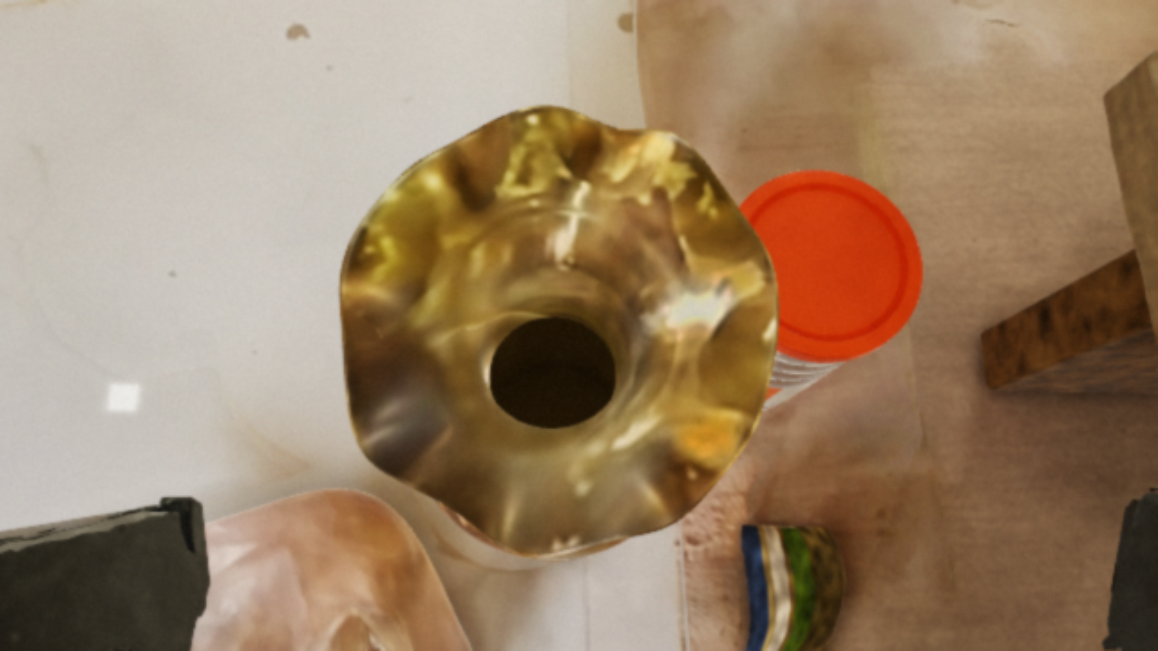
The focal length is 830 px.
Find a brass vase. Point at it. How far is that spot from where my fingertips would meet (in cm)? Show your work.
Where the fingertips would meet: at (653, 564), depth ≈ 7.5 cm
Brass vase: at (493, 366), depth ≈ 39.8 cm
Forward = object depth - fingertip depth = 39.8 - 7.5 = 32.3 cm
Right of the fingertips ≈ -4.8 cm
Down from the fingertips ≈ -0.2 cm
Distance = √(forward² + right² + down²) = √(32.3² + (-4.8)² + (-0.2)²) = 32.7 cm
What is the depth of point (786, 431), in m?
0.526
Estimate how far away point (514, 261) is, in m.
0.240
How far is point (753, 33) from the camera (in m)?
0.608
